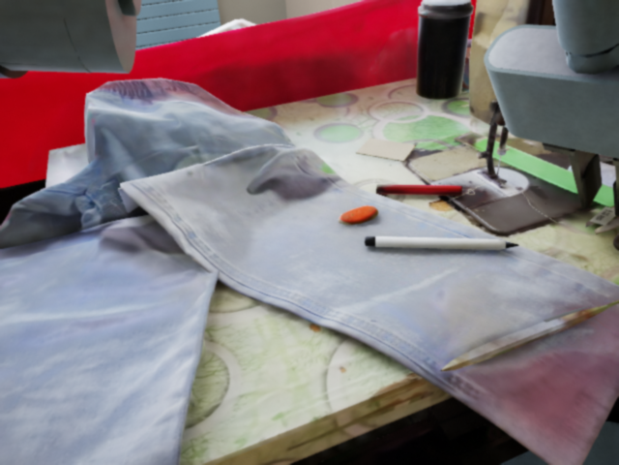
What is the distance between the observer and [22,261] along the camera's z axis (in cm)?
47.4

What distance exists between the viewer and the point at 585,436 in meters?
0.331

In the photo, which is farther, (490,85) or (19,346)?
(490,85)

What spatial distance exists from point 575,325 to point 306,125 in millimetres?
457

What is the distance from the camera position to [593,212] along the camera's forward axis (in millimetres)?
493

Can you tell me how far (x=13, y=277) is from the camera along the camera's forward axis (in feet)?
1.499

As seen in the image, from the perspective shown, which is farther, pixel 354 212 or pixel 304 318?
pixel 354 212

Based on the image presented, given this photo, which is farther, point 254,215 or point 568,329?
point 254,215

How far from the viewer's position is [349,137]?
2.214ft

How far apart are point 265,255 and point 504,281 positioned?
0.691 ft

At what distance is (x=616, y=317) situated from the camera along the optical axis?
0.384m

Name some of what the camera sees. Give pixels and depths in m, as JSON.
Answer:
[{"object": "red marker", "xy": [453, 189], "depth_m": 0.525}, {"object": "white pen", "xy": [368, 242], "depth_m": 0.458}, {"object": "black cylindrical container", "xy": [445, 39], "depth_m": 0.712}, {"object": "beige rectangular slab", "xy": [386, 151], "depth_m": 0.626}]

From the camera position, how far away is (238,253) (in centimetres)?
46.2

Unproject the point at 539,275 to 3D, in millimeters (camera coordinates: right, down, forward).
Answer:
(191, 36, 409)

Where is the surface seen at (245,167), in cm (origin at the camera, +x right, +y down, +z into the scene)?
(-7.0, -7.1, 53.9)

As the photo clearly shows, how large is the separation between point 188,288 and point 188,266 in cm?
3.6

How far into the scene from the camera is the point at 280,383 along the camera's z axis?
0.346 m

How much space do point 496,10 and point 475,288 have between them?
10.08 inches
